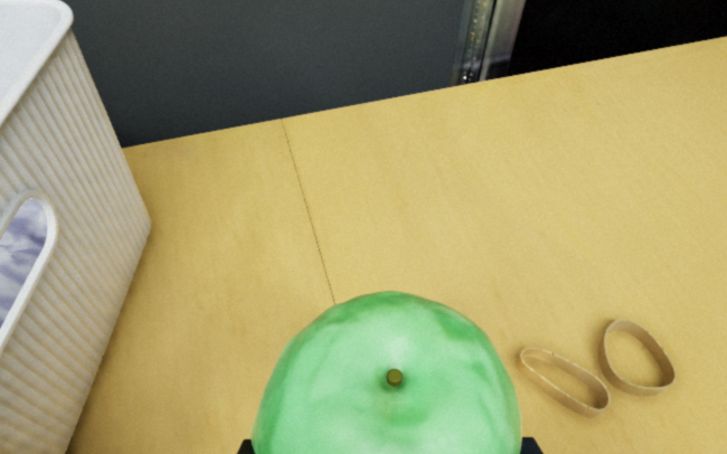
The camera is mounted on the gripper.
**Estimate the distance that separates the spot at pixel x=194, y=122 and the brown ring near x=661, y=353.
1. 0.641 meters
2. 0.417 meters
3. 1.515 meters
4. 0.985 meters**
2

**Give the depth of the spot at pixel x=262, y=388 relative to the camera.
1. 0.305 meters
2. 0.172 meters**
1

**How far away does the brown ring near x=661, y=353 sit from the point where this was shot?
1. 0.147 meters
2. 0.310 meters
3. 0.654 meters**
2

